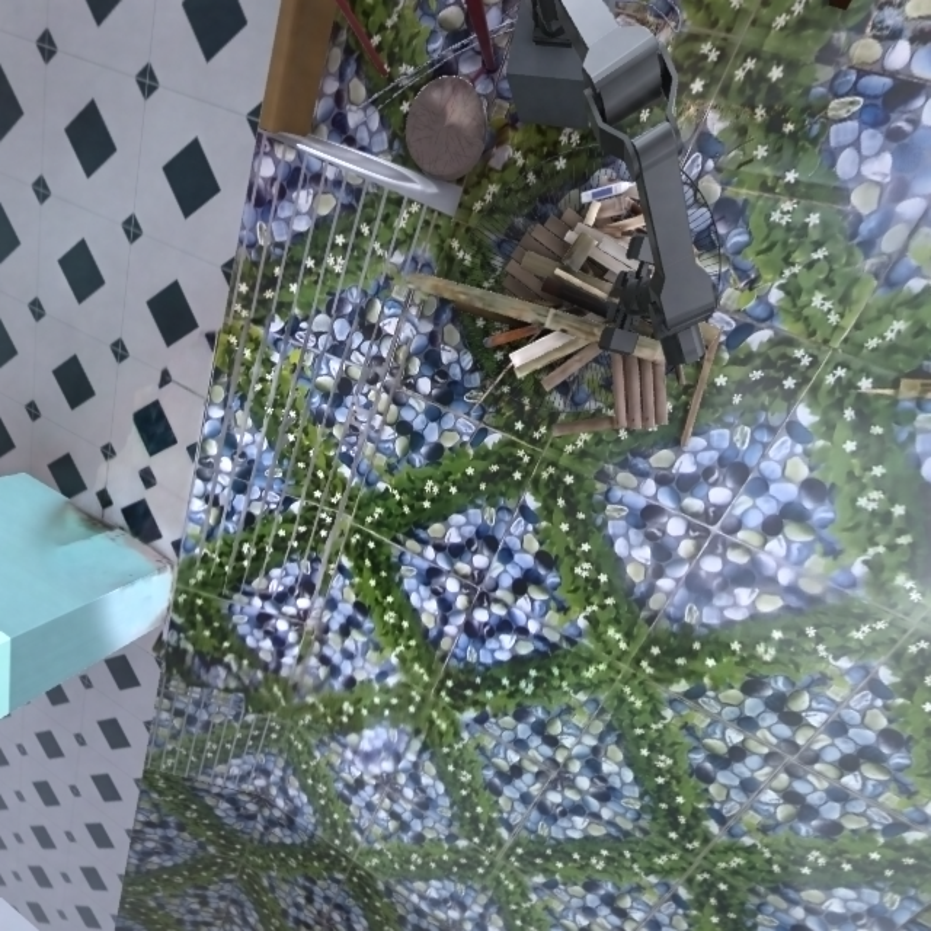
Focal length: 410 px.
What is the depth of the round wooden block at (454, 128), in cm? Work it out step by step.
Actual span: about 17.6 cm
Opposite edges: (406, 128), (487, 128)
Span in the image = 487 - 406 = 81 px
Distance from the camera = focal length * actual span / span in the image = 410 * 17.6 / 81 = 89.1 cm
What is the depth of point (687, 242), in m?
0.49
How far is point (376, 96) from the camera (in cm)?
89.8
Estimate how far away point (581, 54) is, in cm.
50.6
